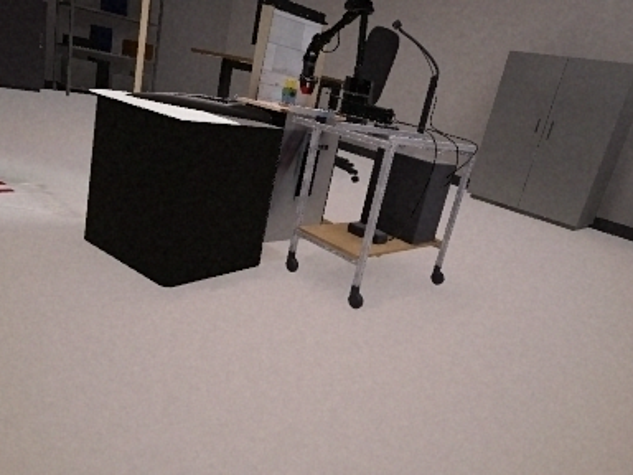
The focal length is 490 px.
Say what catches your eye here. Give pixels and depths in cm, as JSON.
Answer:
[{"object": "box", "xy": [215, 203], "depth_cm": 145.7}]

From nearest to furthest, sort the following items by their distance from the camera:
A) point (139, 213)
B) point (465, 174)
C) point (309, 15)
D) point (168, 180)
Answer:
point (168, 180), point (139, 213), point (465, 174), point (309, 15)

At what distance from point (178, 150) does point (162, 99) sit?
314 mm

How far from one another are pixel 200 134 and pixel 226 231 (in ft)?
1.12

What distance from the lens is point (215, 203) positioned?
4.780ft

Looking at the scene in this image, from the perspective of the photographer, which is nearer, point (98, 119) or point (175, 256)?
point (175, 256)

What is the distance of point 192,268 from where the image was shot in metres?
1.47

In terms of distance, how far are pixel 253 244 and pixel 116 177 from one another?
0.49 m

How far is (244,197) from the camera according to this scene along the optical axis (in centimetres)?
155.2

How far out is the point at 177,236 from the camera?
54.45 inches

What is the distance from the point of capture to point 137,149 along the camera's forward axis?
140.3cm

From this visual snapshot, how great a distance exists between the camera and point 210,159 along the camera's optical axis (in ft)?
4.53

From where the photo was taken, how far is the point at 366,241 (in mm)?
1496

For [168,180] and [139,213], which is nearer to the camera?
[168,180]

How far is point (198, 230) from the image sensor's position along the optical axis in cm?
143.9

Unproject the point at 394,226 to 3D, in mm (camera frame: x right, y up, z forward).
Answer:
(288, 39, 1803)

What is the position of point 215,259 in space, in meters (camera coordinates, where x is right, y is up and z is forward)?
(-0.322, -0.071, 1.540)

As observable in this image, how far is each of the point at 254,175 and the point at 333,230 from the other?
36.4 centimetres
